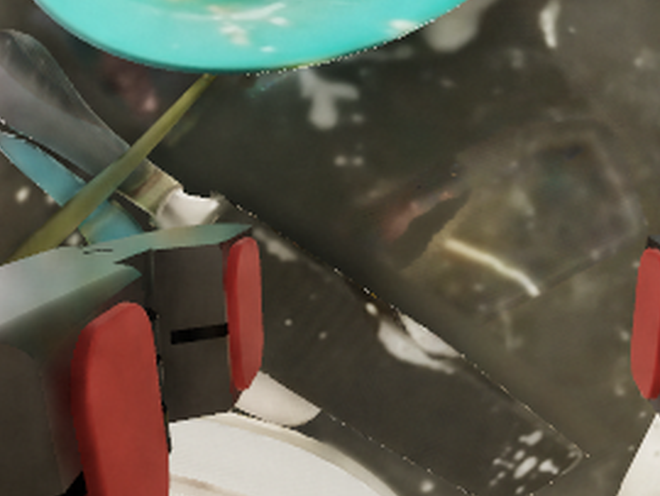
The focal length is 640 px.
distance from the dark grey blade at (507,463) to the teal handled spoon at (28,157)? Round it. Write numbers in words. Twenty-four centimetres
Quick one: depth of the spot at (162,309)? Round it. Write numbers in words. Thirteen centimetres
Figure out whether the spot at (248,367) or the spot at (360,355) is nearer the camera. The spot at (248,367)
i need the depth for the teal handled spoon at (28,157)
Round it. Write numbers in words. Twenty-five centimetres
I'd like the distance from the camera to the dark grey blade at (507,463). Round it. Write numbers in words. Twenty-five centimetres
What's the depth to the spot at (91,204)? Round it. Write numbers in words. Twenty-four centimetres
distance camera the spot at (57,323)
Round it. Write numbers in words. Seven centimetres
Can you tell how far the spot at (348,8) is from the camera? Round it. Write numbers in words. Twenty-one centimetres
